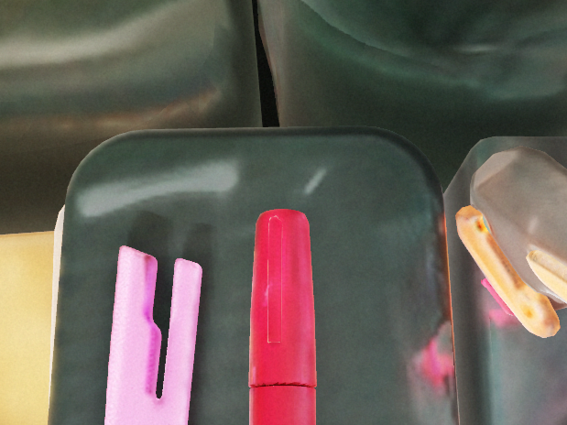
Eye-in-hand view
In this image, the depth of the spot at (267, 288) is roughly 222 millimeters.
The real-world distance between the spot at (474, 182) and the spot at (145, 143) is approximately 126 millimeters.
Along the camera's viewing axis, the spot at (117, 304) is 278 millimeters out.
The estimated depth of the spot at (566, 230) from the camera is 239 millimeters.
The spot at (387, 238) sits 291 millimeters from the camera.
